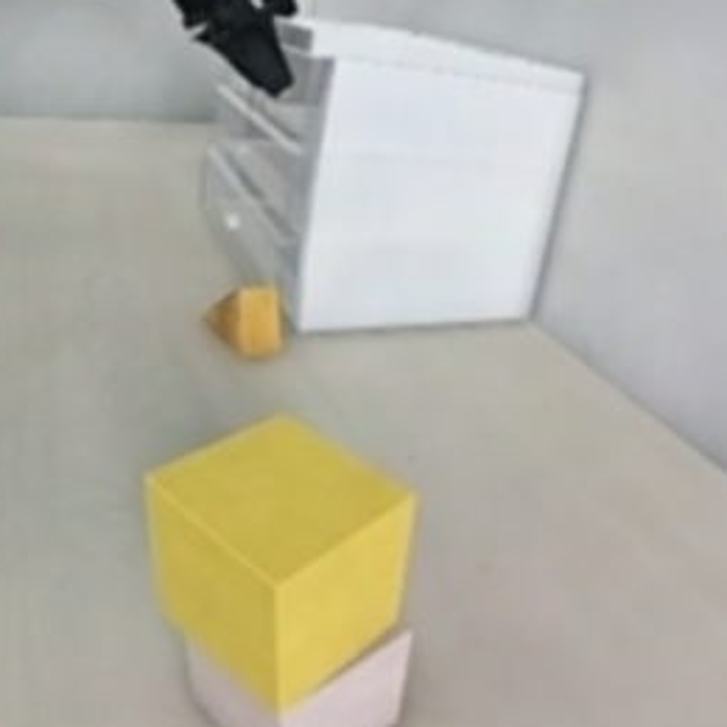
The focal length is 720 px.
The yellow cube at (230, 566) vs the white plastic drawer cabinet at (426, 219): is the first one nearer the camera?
Yes
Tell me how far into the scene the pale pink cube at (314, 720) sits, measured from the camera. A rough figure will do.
Around 9 in.
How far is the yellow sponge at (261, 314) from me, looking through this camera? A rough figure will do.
The depth is 21 in.
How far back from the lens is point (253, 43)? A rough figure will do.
It's 20 in away.
